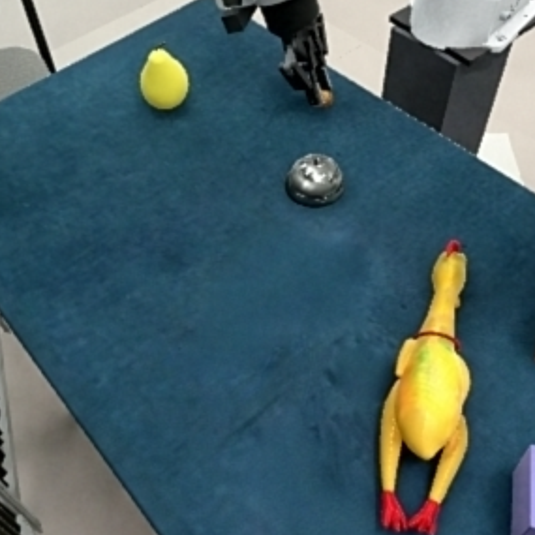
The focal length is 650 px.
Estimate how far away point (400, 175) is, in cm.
86.9
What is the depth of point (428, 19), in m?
1.012
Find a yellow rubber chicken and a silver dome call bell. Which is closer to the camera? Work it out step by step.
Yellow rubber chicken: at (442, 391), depth ~ 61.3 cm
Silver dome call bell: at (308, 183), depth ~ 83.2 cm
Compare the depths: 61.3 < 83.2
Closer: yellow rubber chicken
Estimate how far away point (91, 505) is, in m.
1.360
